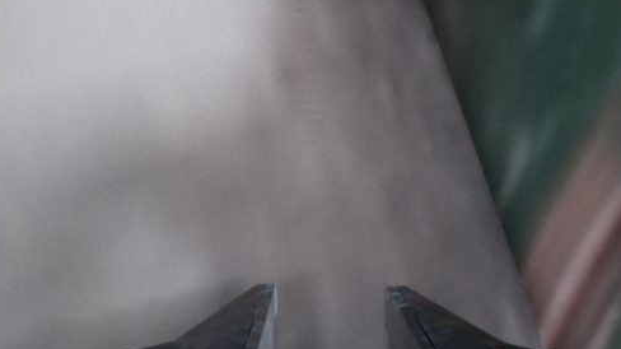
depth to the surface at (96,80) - 8.5cm
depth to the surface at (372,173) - 13.0cm
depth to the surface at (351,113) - 12.9cm
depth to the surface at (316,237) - 11.2cm
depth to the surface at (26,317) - 7.2cm
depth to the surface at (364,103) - 13.4cm
